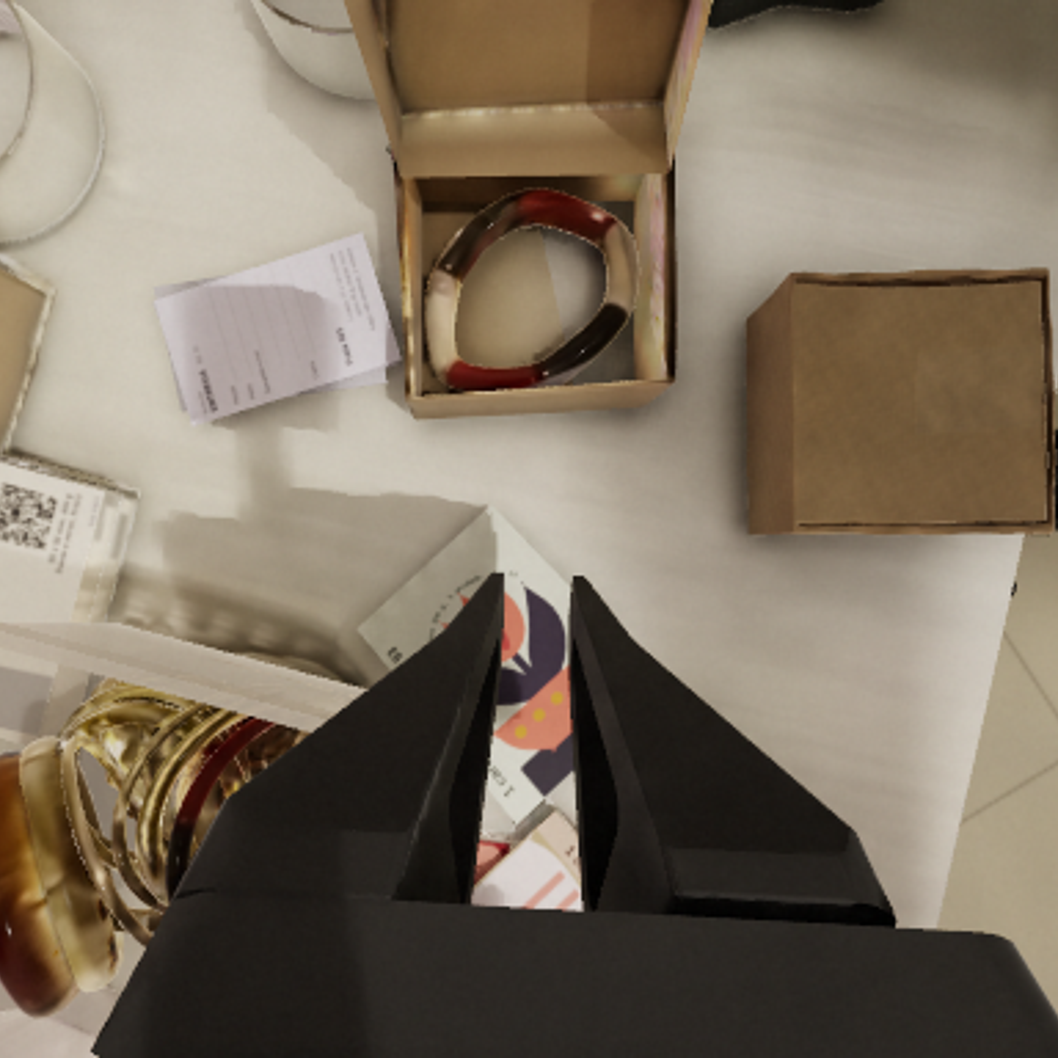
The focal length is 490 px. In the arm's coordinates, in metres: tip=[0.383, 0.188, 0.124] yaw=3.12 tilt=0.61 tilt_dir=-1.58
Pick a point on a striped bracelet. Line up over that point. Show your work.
Striped bracelet: at (491, 378)
Where the gripper would land: (537, 574)
Offset right in the image ≈ -0.018 m
Offset up in the image ≈ 0.065 m
Image right, in the arm's axes = (cos(yaw), sin(yaw)) = (cos(3.12), sin(3.12)) = (-1.000, 0.022)
Image up, in the arm's axes = (-sin(yaw), cos(yaw)) = (-0.022, -1.000)
Move = offset right * image right + offset up * image up = -0.018 * (-1.000, 0.022) + 0.065 * (-0.022, -1.000) = (0.017, -0.065) m
Goal = tip + move = (0.383, 0.188) + (0.017, -0.065) = (0.400, 0.123) m
Distance to move = sqrt(0.017^2 + (-0.065)^2) = 0.067 m
Lined up already (within 0.02 m)? 0.067 >= 0.02, so no
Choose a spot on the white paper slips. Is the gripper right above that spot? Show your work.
White paper slips: at (230, 359)
Where the gripper would land: (537, 574)
Offset right in the image ≈ -0.114 m
Offset up in the image ≈ 0.072 m
Image right, in the arm's axes = (cos(yaw), sin(yaw)) = (cos(3.12), sin(3.12)) = (-1.000, 0.022)
Image up, in the arm's axes = (-sin(yaw), cos(yaw)) = (-0.022, -1.000)
Move = offset right * image right + offset up * image up = -0.114 * (-1.000, 0.022) + 0.072 * (-0.022, -1.000) = (0.112, -0.075) m
Goal = tip + move = (0.383, 0.188) + (0.112, -0.075) = (0.495, 0.113) m
Distance to move = sqrt(0.112^2 + (-0.075)^2) = 0.135 m
Lined up (within 0.02 m)? 0.135 >= 0.02, so no
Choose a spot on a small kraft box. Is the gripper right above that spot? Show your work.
Small kraft box: at (918, 381)
Where the gripper would land: (537, 574)
Offset right in the image ≈ 0.107 m
Offset up in the image ≈ 0.062 m
Image right, in the arm's axes = (cos(yaw), sin(yaw)) = (cos(3.12), sin(3.12)) = (-1.000, 0.022)
Image up, in the arm's axes = (-sin(yaw), cos(yaw)) = (-0.022, -1.000)
Move = offset right * image right + offset up * image up = 0.107 * (-1.000, 0.022) + 0.062 * (-0.022, -1.000) = (-0.108, -0.060) m
Goal = tip + move = (0.383, 0.188) + (-0.108, -0.060) = (0.275, 0.128) m
Distance to move = sqrt((-0.108)^2 + (-0.060)^2) = 0.124 m
Lined up (within 0.02 m)? 0.124 >= 0.02, so no
